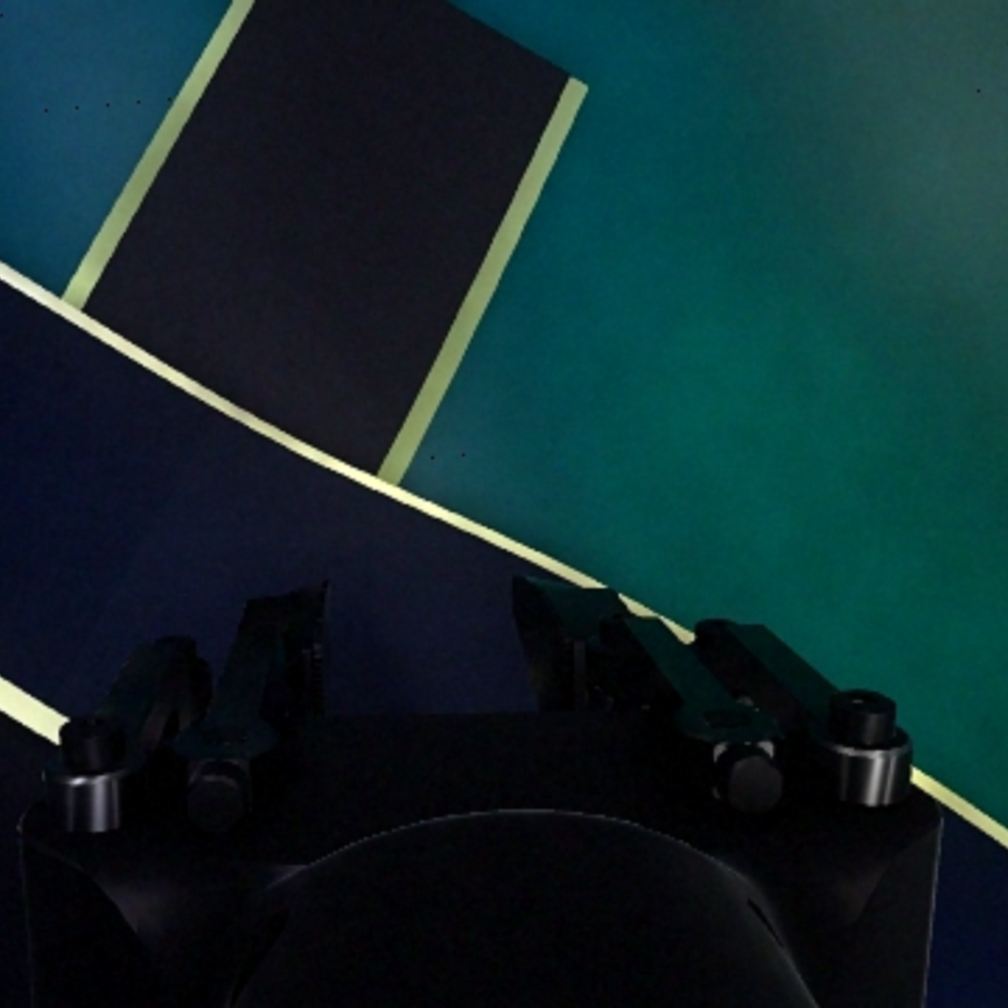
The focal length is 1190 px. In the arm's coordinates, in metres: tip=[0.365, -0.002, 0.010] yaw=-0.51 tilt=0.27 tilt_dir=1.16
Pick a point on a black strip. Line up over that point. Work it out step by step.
Black strip: pixel (362, 166)
Going straight down, the gripper lands at: (418, 589)
Offset right in the image ≈ -0.010 m
Offset up in the image ≈ 0.098 m
Image right, in the arm's axes = (cos(yaw), sin(yaw)) = (cos(-0.51), sin(-0.51)) = (0.873, -0.488)
Image up, in the arm's axes = (-sin(yaw), cos(yaw)) = (0.488, 0.873)
Move = offset right × image right + offset up × image up = -0.010 × (0.873, -0.488) + 0.098 × (0.488, 0.873) = (0.039, 0.090) m
Goal = tip + move = (0.365, -0.002) + (0.039, 0.090) = (0.404, 0.088) m
Length of the move = √(0.039² + 0.090²) = 0.098 m
Lined up already (within 0.02 m)? 0.098 ≥ 0.02, so no
